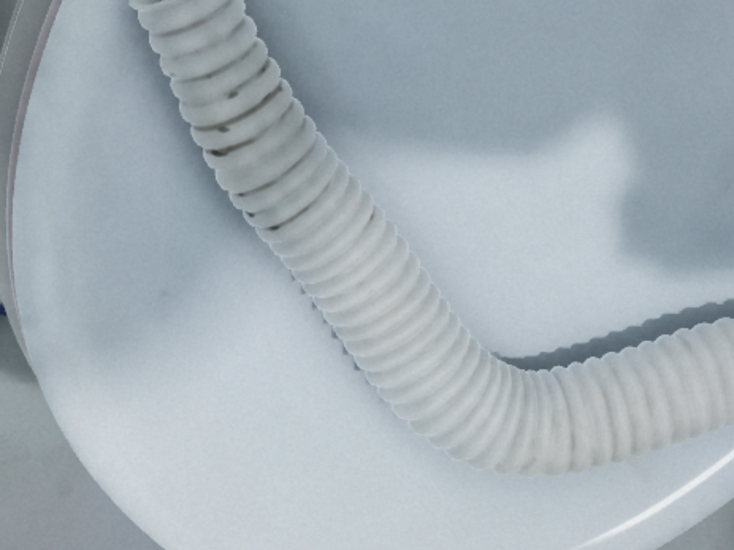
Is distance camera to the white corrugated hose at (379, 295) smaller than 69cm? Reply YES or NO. NO
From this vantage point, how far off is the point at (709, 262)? 162cm
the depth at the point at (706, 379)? 158cm
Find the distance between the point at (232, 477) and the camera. 157cm
